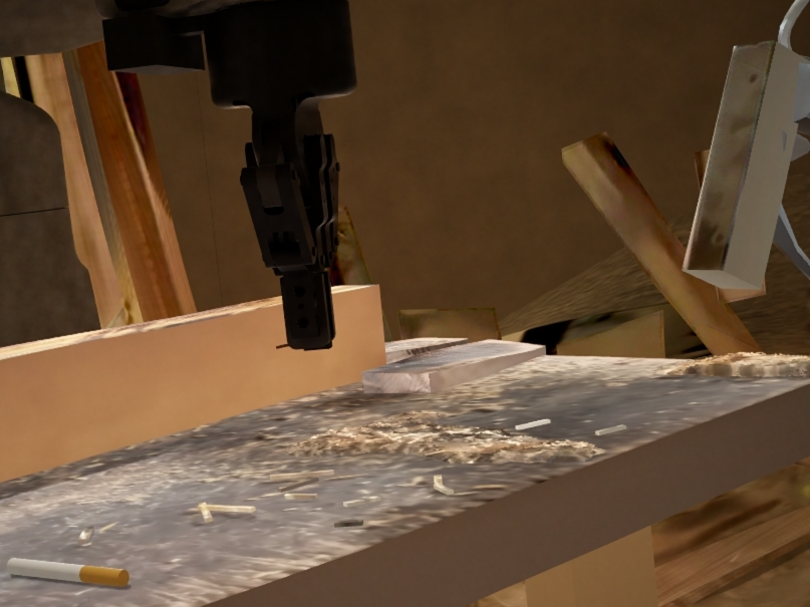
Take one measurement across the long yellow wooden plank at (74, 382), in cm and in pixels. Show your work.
Actual size ≈ 8.3 cm
Edges: (64, 336), (91, 456)
Apparent size = √((91 − 64)² + (456 − 336)²) = 123 px
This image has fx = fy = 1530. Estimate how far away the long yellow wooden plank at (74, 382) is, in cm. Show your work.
Distance from the camera = focal length × actual size ÷ apparent size = 1530 × 8.3 ÷ 123 = 103.2 cm
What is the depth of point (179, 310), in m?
1.934
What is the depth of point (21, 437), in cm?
94.8
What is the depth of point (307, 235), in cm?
74.8
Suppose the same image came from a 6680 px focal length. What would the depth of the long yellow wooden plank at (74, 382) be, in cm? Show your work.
Distance from the camera = focal length × actual size ÷ apparent size = 6680 × 8.3 ÷ 123 = 450.8 cm
